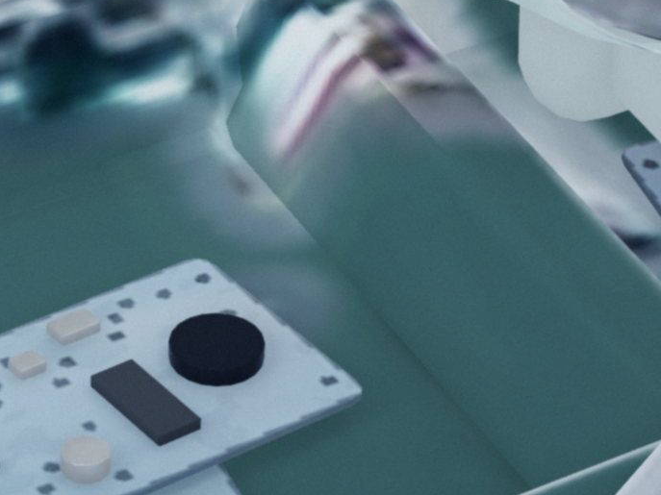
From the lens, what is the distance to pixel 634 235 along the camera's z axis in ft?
1.628

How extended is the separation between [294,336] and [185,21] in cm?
4.7

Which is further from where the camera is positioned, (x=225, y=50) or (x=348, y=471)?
(x=225, y=50)

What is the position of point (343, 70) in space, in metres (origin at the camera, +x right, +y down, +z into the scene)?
(0.002, -0.022, 0.482)

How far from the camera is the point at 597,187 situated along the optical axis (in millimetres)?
502

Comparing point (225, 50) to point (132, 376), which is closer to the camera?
point (132, 376)

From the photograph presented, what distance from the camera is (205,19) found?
0.493m

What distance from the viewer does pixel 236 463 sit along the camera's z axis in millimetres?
458

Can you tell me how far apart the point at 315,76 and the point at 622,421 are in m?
0.068

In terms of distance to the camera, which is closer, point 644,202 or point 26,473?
point 26,473

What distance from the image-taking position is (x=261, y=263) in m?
0.485

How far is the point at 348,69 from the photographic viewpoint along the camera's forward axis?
481mm

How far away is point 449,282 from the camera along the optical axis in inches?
18.47

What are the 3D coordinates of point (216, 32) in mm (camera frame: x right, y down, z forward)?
(-15, -28, 495)

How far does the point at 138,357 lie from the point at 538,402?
0.162ft

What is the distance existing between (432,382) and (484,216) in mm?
23

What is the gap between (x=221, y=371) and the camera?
460mm
